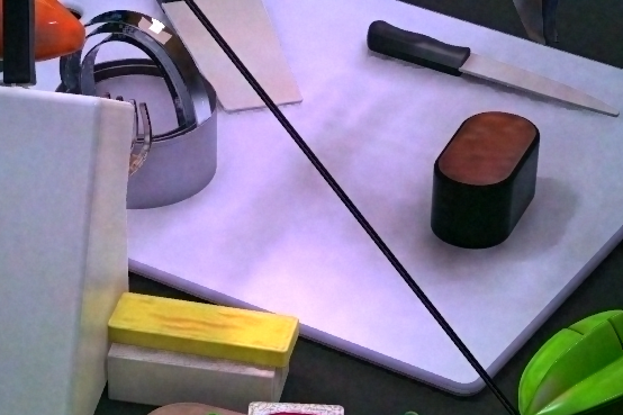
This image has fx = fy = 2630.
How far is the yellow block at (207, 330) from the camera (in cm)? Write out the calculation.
Real size ≈ 7.7 cm
Edge pixels: (111, 316), (295, 343)
Apparent size = √((295 - 111)² + (343 - 316)²) = 186 px
Depth = focal length · real size / apparent size = 2630 · 7.7 / 186 = 108.9 cm
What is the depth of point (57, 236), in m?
1.025
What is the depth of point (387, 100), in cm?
127.9
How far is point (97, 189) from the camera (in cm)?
103.1
